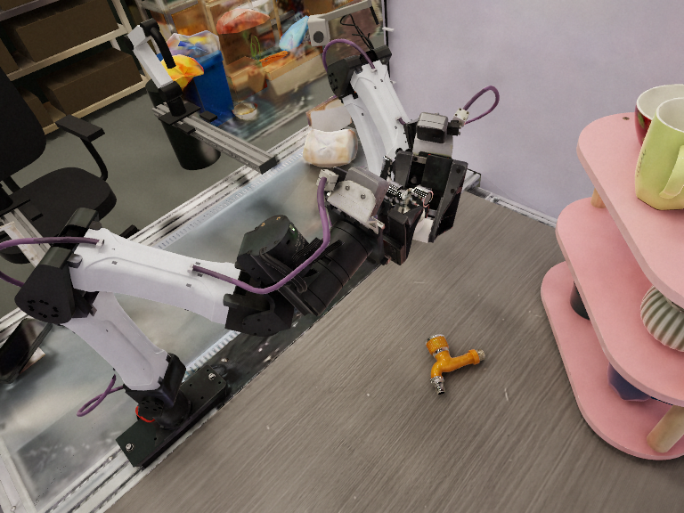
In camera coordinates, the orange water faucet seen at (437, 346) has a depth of 856 mm.
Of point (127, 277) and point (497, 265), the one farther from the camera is point (497, 265).
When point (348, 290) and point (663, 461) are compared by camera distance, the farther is point (348, 290).
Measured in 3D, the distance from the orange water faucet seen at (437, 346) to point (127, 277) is 551 mm.
